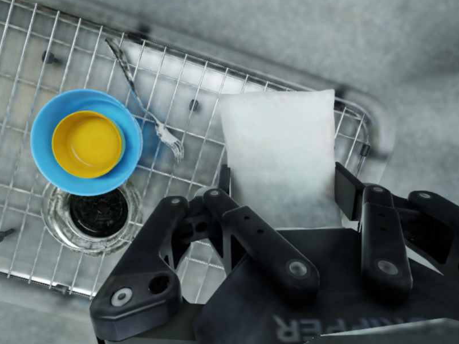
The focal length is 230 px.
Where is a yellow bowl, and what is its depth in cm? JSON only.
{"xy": [94, 150], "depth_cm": 28.3}
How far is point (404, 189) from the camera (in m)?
0.252
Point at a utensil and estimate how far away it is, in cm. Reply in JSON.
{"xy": [160, 131], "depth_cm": 28.5}
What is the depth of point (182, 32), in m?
0.277
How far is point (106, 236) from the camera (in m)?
0.334
